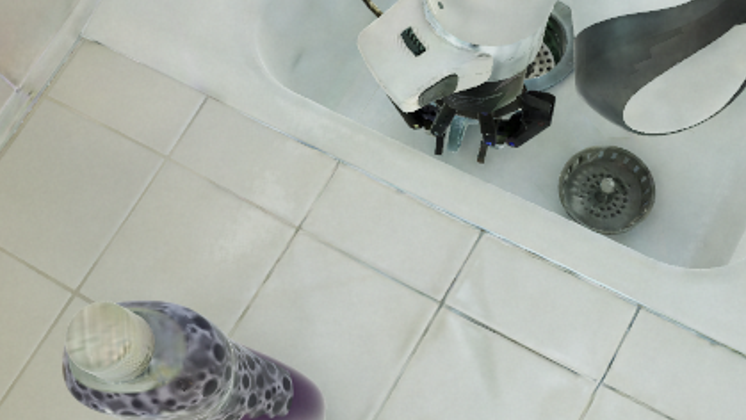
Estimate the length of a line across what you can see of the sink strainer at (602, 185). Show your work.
Actual size ~ 8.3 cm
Endpoints: (573, 155), (640, 223)
Apparent size = sqrt((640 - 573)**2 + (223 - 155)**2) = 95 px
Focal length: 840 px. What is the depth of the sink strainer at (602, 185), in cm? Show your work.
Distance from the camera = focal length * actual size / apparent size = 840 * 8.3 / 95 = 73.4 cm
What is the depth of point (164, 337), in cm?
32.8
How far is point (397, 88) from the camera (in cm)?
56.1
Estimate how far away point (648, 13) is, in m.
0.439
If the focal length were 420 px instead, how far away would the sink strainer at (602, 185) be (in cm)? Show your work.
Distance from the camera = focal length * actual size / apparent size = 420 * 8.3 / 95 = 36.7 cm
